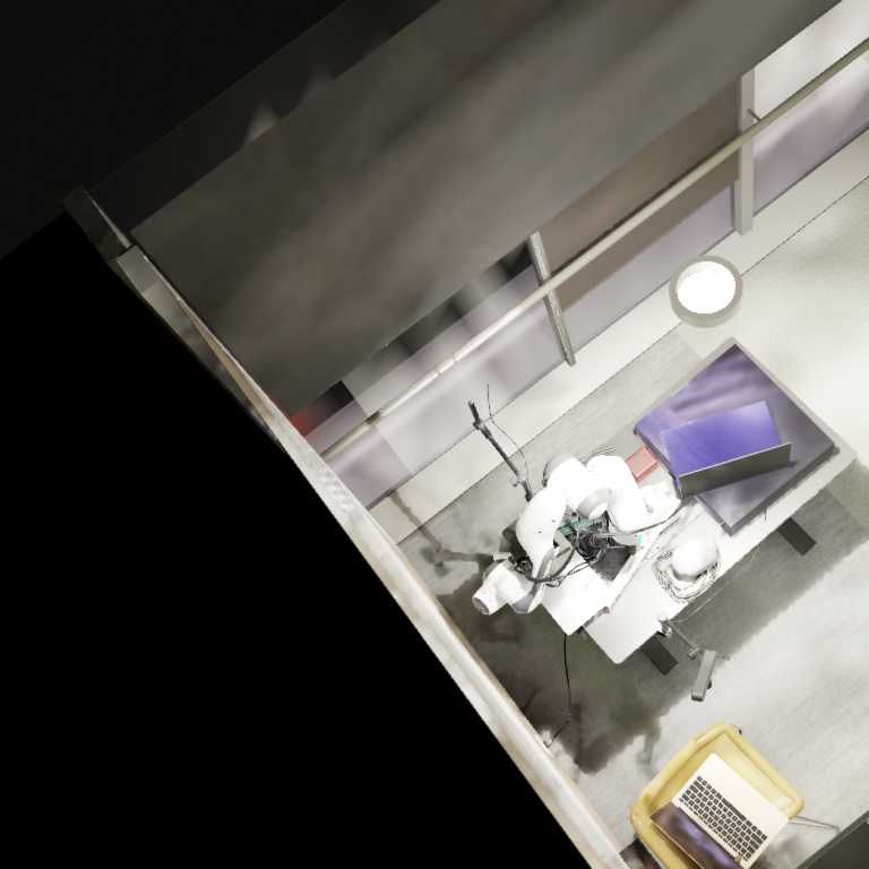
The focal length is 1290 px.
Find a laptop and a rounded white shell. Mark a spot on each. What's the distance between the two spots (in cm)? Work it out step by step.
Laptop: at (708, 824), depth ≈ 409.4 cm
Rounded white shell: at (683, 562), depth ≈ 416.4 cm
Difference in the image plane ≈ 82.3 cm
Depth difference = 416.4 - 409.4 = 7.0 cm
Straight-line distance = √(difference in the image plane² + depth difference²) = √(82.3² + 7.0²) = 82.6 cm
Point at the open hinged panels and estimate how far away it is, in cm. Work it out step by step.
Location: (753, 445)
Edge pixels: (671, 465), (777, 433)
Size in pixels = √((777 - 671)² + (465 - 433)²) = 111 px
True size ≈ 35.6 cm
Distance = focal length · true size / size in pixels = 1290 · 35.6 / 111 = 413.7 cm
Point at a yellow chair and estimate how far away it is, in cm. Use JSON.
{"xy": [749, 767], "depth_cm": 414.1}
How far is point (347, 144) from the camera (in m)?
3.397
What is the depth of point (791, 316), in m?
5.449
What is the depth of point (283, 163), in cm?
330.2
